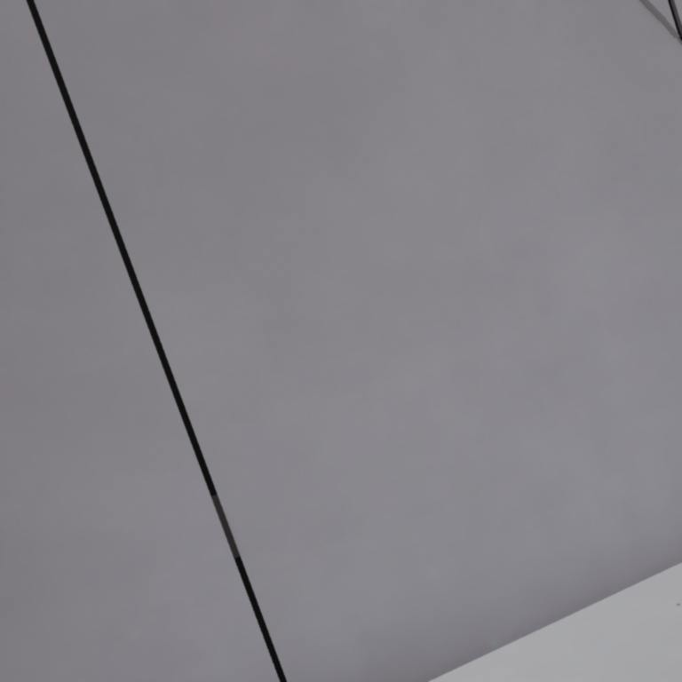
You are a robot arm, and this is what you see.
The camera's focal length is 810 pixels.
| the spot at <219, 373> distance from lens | 47.2 cm. |
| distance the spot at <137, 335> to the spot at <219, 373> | 5.2 cm. |
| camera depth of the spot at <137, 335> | 46.2 cm. |
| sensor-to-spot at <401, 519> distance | 49.6 cm. |
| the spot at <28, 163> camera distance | 44.9 cm. |
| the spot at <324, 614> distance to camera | 48.7 cm. |
